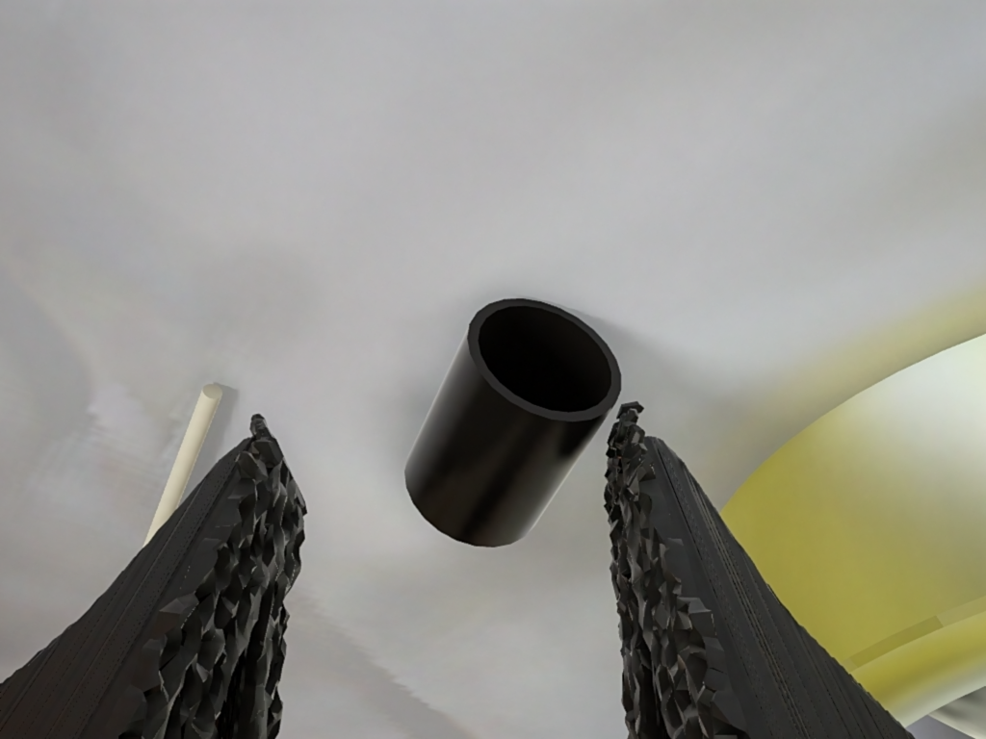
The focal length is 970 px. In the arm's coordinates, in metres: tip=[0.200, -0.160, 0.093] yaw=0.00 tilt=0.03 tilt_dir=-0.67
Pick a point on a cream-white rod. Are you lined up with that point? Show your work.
Cream-white rod: pixel (202, 414)
Spot straight below the gripper: (454, 399)
Error right in the picture ≈ -0.031 m
Error up in the picture ≈ -0.002 m
Picture right, in the arm's axes = (cos(yaw), sin(yaw)) = (cos(0.00), sin(0.00)) = (1.000, 0.000)
Picture up, in the arm's axes = (-sin(yaw), cos(yaw)) = (0.000, 1.000)
Move = error right * picture right + error up * picture up = -0.031 * (1.000, 0.000) + (-0.002) * (0.000, 1.000) = (-0.031, -0.002) m
New position = tip + move = (0.200, -0.160) + (-0.031, -0.002) = (0.169, -0.162) m
Distance to move = sqrt((-0.031)^2 + (-0.002)^2) = 0.031 m
Lined up (within 0.02 m)? 0.031 >= 0.02, so no
